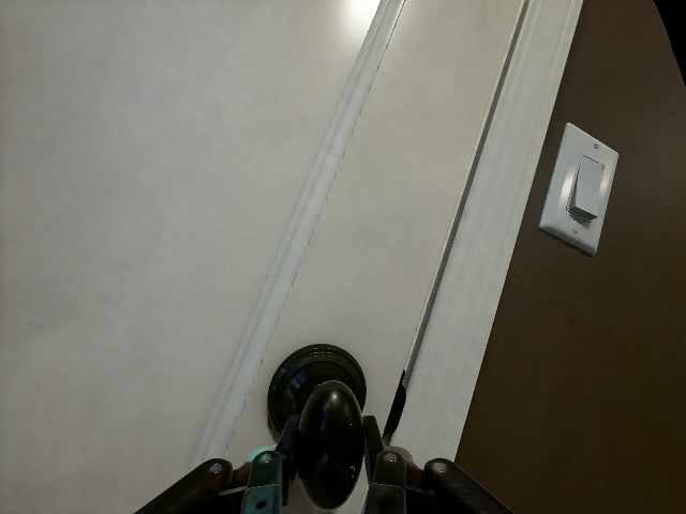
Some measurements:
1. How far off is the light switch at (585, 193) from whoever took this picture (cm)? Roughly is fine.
26 cm
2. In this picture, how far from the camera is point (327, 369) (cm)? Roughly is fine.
18 cm
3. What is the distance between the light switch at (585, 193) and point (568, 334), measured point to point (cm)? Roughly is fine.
14 cm
